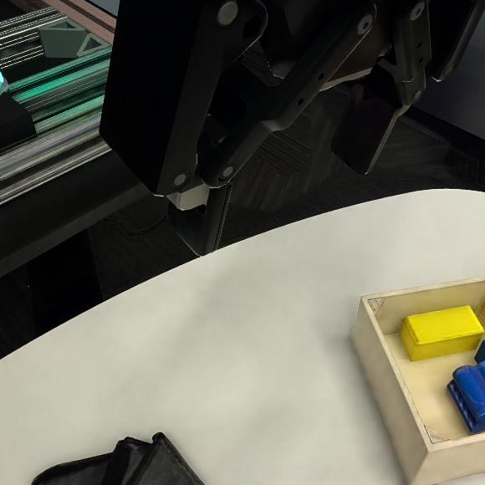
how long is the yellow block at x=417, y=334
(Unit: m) approximately 0.068 meters
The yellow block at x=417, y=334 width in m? approximately 0.038 meters
